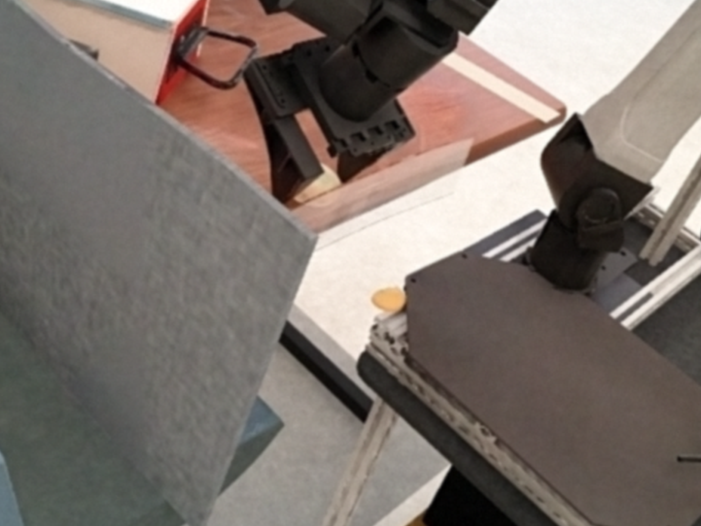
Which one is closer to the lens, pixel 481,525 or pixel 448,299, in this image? Pixel 448,299
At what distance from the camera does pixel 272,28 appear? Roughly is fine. 103 cm
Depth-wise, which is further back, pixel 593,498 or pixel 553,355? Pixel 553,355
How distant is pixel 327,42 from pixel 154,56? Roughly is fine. 17 cm
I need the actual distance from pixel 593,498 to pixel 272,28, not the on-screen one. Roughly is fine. 63 cm
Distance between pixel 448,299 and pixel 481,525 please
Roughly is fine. 46 cm
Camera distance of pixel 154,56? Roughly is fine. 81 cm
